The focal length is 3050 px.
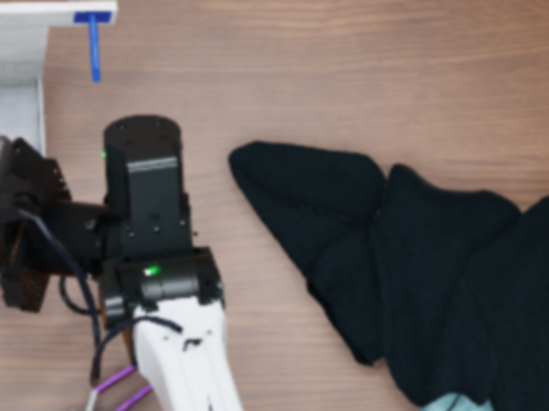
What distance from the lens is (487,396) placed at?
2417mm

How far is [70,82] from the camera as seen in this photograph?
254.4 cm

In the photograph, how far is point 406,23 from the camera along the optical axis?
2.596 metres

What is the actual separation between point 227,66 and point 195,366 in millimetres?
528

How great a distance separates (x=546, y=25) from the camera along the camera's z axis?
2.611m

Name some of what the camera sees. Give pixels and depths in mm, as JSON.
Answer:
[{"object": "dark clothes", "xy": [542, 342], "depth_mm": 2436}]

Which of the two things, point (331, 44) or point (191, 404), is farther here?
point (331, 44)

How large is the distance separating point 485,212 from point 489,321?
4.18 inches

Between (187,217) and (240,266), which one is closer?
(187,217)

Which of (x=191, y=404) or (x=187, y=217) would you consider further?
(x=187, y=217)

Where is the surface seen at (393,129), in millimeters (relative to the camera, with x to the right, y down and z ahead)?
(100, -64, 2566)

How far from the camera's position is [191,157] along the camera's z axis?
2536 mm

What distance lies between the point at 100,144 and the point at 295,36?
7.58 inches

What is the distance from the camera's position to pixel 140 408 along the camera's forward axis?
8.087 feet

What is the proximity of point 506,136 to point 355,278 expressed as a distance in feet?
0.633

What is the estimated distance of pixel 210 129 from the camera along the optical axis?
2.546m

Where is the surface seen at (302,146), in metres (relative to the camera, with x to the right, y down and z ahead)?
(0.023, -0.049, 2.532)

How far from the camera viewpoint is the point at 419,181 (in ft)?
8.236
